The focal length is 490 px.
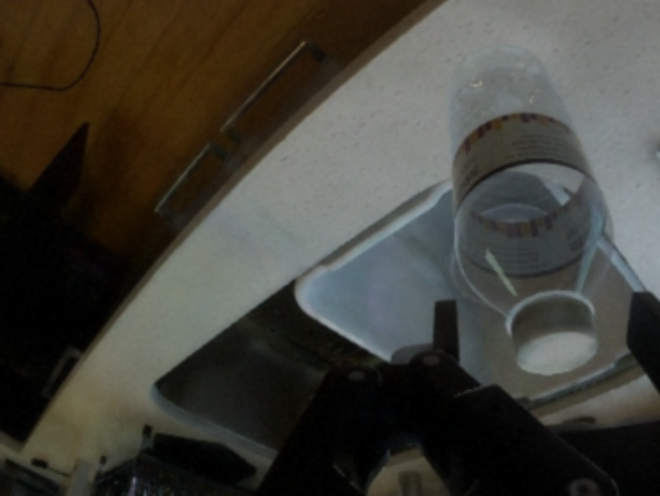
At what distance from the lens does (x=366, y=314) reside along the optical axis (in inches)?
23.20

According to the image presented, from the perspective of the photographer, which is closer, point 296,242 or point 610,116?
point 610,116

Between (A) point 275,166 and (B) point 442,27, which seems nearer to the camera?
(B) point 442,27

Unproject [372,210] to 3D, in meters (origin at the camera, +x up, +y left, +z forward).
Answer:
(0.029, -0.032, 0.376)

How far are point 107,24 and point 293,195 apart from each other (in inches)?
47.77

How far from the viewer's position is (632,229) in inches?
13.55

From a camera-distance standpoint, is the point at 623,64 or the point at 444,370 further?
the point at 623,64

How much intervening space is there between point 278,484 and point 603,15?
0.29 metres

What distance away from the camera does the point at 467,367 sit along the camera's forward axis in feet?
2.20

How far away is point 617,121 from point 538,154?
0.547ft

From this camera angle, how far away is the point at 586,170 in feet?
0.56

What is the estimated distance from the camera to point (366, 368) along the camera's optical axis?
0.12 meters

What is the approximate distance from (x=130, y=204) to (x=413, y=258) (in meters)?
1.35

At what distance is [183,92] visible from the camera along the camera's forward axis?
1363 millimetres

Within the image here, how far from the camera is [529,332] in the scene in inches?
5.58

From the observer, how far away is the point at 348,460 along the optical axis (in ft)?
0.32

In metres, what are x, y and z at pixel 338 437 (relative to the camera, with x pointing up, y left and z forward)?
(-0.038, -0.001, 0.093)
